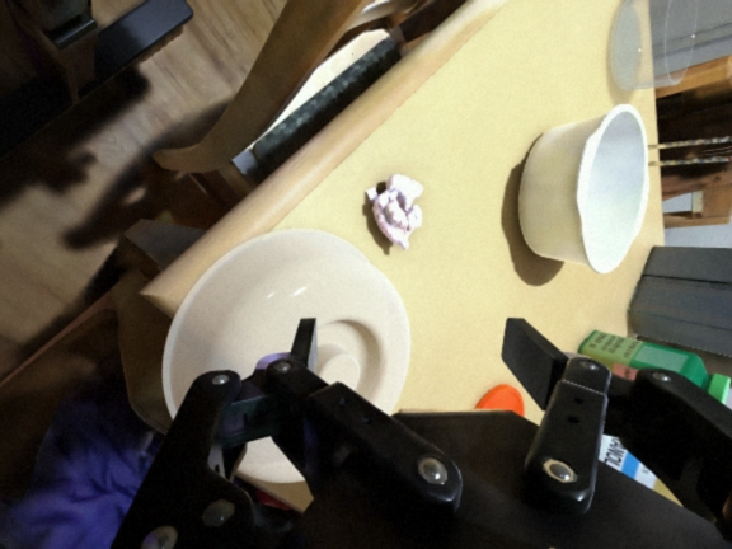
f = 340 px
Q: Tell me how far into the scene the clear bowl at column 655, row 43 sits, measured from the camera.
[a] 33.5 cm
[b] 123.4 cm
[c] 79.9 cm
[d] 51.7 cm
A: [d]
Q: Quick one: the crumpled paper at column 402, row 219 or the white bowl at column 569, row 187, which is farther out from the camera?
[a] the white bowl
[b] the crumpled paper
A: [a]
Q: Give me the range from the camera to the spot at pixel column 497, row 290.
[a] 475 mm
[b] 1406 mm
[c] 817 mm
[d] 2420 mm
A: [a]
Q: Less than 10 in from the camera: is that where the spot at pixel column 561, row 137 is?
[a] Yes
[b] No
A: [b]
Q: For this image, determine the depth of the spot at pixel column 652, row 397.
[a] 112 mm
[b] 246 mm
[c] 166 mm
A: [a]
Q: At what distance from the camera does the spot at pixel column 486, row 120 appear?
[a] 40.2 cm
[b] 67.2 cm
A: [a]
